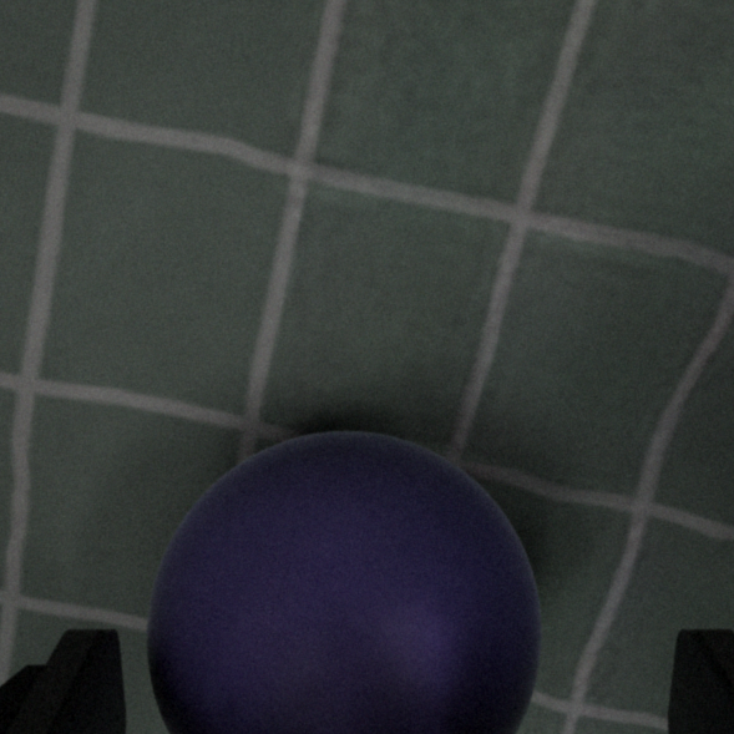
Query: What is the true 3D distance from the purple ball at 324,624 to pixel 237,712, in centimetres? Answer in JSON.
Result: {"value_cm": 1.7}
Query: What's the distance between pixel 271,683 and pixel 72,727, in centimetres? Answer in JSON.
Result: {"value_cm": 2.6}
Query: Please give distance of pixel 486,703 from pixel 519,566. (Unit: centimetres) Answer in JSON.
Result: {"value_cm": 2.1}
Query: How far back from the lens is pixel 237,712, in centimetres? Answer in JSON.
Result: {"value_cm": 11.4}
